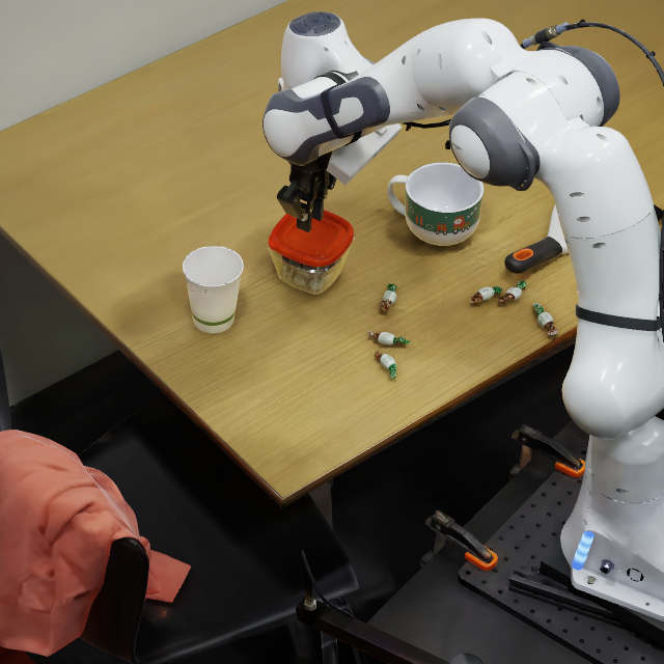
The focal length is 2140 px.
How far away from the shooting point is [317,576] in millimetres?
3161

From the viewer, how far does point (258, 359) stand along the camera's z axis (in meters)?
3.13

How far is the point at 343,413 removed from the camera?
3.06 m

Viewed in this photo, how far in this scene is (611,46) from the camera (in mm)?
3701

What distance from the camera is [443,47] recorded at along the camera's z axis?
2529mm

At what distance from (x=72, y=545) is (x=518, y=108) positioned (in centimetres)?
85.0

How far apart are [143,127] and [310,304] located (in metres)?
0.50

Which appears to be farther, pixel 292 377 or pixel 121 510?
pixel 292 377

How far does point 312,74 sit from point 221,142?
2.157 feet

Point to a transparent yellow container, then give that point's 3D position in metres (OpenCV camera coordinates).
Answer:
(294, 273), at (-0.057, -0.087, 3.200)

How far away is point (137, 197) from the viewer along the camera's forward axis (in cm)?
337.7

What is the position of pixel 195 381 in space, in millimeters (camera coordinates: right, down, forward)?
(-197, 71, 3092)

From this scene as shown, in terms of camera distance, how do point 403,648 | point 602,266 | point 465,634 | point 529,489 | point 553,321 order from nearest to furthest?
point 403,648 < point 602,266 < point 465,634 < point 529,489 < point 553,321

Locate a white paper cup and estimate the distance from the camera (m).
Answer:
(213, 272), 3.168 m

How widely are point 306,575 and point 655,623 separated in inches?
22.79

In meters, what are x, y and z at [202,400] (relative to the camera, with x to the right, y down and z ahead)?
(-0.185, 0.099, 3.064)

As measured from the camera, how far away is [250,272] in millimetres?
3261

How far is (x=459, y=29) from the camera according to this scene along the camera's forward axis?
2523 mm

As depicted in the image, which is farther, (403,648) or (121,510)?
(121,510)
